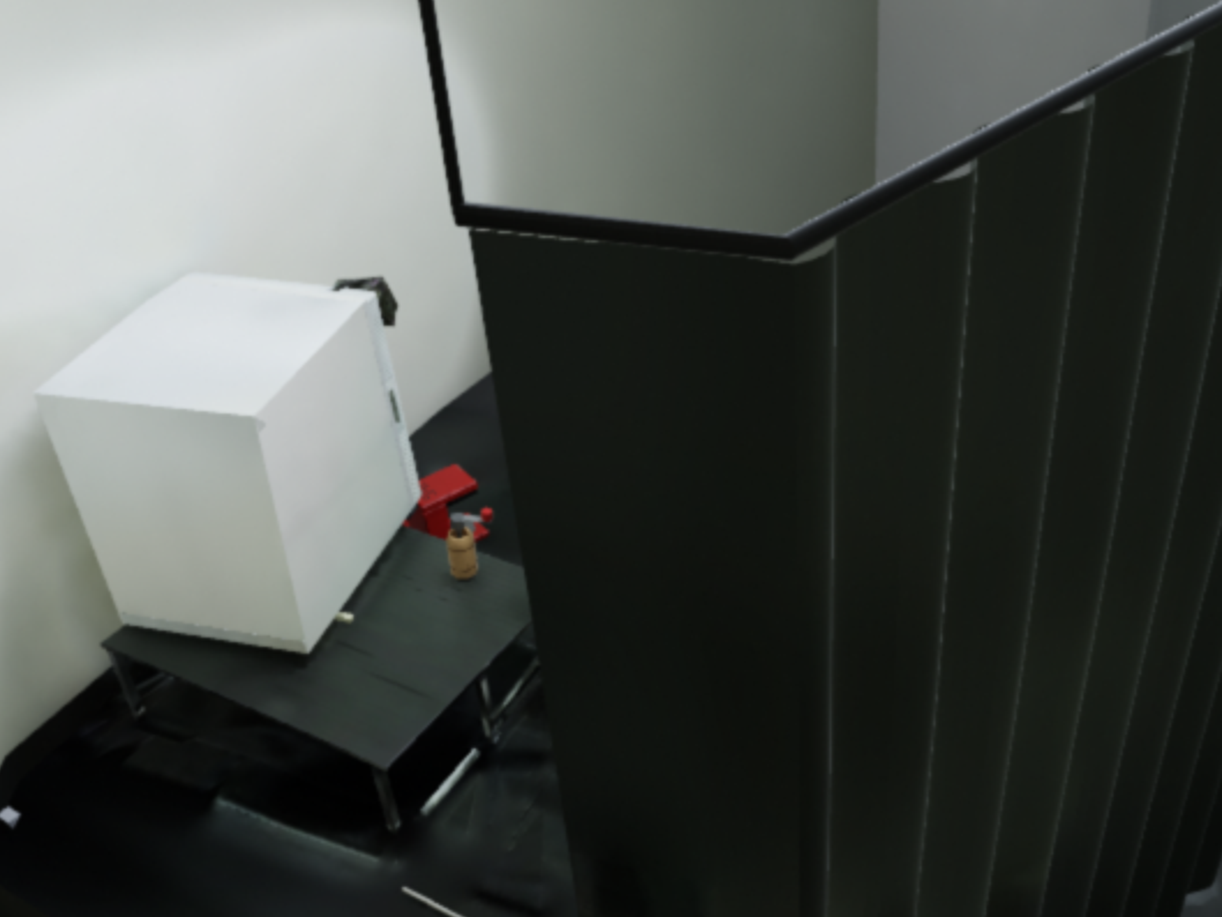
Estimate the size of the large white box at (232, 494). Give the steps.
Real size ≈ 63.2 cm
Opposite edges: (207, 272), (249, 644)
Size in the image = √((249 − 207)² + (644 − 272)²) = 374 px
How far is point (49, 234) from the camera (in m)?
2.143
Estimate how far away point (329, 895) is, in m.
2.135
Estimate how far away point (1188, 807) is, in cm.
258.2
